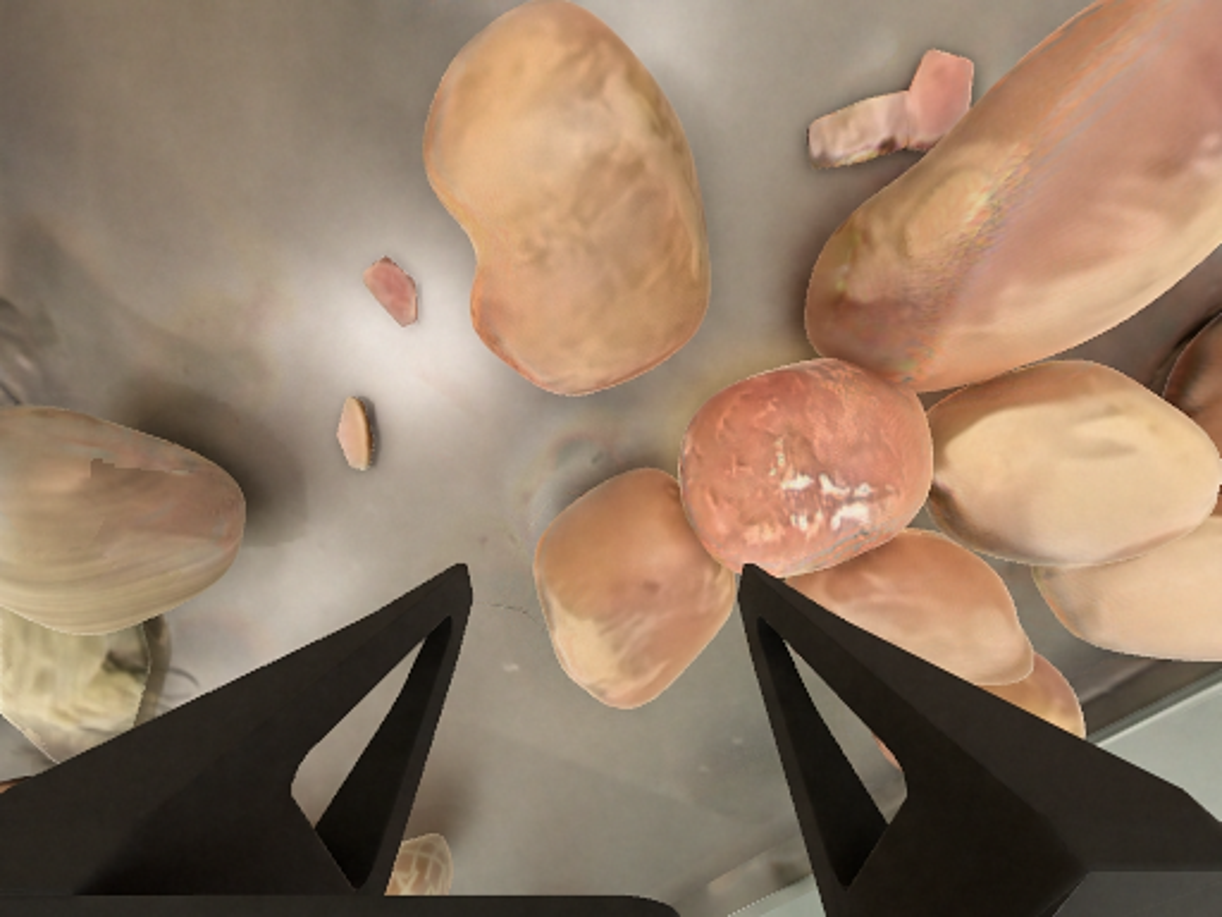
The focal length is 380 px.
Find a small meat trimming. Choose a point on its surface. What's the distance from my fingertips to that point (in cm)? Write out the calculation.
Where the fingertips would meet: at (605, 581), depth ≈ 11.4 cm
Small meat trimming: at (359, 428), depth ≈ 26.6 cm
Ahead = object depth - fingertip depth = 26.6 - 11.4 = 15.2 cm
Right of the fingertips ≈ -17.6 cm
Down from the fingertips ≈ -5.7 cm
Total distance = √(ahead² + right² + down²) = √(15.2² + (-17.6)² + (-5.7)²) = 23.9 cm
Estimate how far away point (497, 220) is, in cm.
14.8
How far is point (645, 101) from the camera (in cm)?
14.1
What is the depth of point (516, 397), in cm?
26.6
